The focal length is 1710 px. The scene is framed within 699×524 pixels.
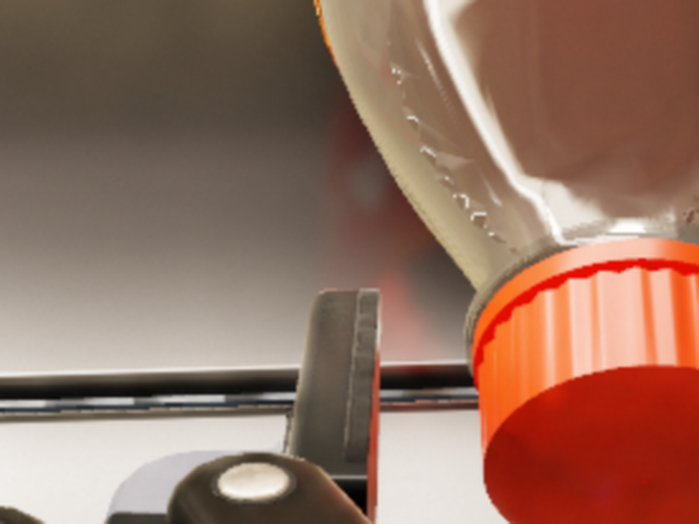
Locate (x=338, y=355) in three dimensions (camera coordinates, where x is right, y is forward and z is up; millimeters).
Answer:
(-1, 144, -8)

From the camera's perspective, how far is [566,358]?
0.154 meters

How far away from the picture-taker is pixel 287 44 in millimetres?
265

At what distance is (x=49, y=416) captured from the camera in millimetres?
216

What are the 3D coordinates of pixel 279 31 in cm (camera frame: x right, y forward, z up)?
(-1.1, 26.7, 3.6)

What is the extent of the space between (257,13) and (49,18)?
3.3 centimetres

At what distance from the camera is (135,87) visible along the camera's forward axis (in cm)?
25.8

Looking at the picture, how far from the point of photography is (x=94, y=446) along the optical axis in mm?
212

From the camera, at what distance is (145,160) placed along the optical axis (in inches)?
9.71

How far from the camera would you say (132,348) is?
222mm

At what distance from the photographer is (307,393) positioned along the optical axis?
138mm

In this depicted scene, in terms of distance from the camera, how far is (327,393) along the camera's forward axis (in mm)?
138

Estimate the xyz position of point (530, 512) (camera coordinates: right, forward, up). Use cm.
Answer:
(1.7, 16.4, -2.4)
